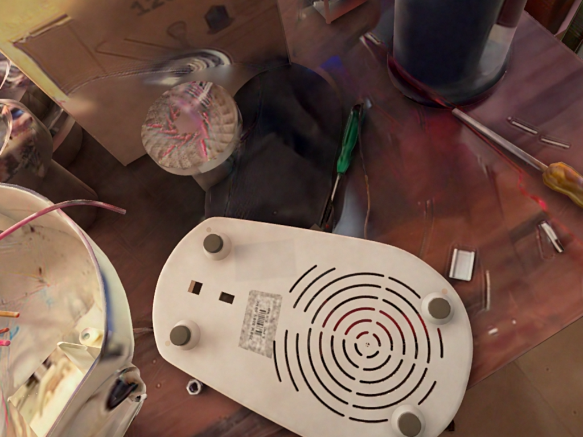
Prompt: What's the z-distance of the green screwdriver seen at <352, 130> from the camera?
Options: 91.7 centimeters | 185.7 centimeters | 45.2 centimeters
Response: 45.2 centimeters

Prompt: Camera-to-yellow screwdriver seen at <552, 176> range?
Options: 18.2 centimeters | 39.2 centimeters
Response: 39.2 centimeters

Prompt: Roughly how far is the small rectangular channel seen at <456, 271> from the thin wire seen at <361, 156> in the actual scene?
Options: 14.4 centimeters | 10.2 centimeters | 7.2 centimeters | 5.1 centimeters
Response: 14.4 centimeters

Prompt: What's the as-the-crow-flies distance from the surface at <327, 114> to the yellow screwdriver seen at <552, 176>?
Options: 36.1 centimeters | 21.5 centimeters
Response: 21.5 centimeters

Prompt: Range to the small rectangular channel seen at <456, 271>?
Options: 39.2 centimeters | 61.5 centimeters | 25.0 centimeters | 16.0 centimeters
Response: 39.2 centimeters

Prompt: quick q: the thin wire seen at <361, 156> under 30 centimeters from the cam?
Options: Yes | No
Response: No

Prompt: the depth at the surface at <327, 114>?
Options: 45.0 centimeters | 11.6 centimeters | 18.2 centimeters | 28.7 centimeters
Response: 45.0 centimeters

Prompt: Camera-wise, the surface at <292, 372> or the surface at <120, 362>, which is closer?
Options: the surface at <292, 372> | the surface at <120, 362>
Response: the surface at <120, 362>

